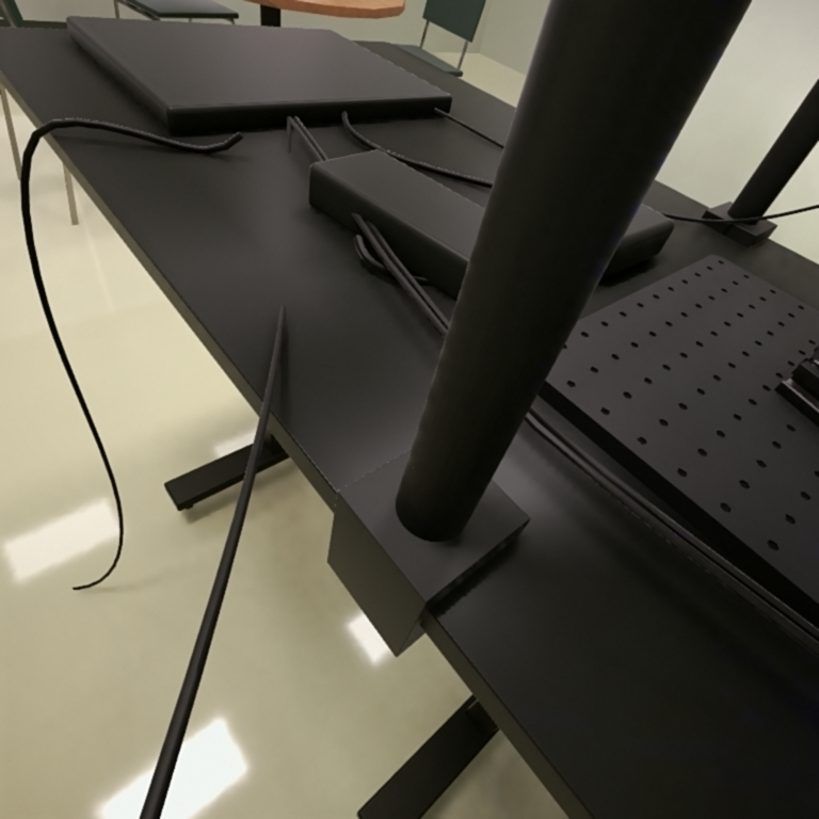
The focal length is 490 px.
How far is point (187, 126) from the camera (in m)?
0.446
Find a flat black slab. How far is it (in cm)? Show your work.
Position in the image: (222, 71)
Opposite edges: (108, 74), (445, 91)
Apparent span = sqrt((445 - 108)^2 + (91 - 74)^2) = 337 px
Actual span ≈ 37.7 cm
Depth = focal length * actual span / apparent span = 490 * 37.7 / 337 = 54.8 cm
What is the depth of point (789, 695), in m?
0.202
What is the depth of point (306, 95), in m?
0.517
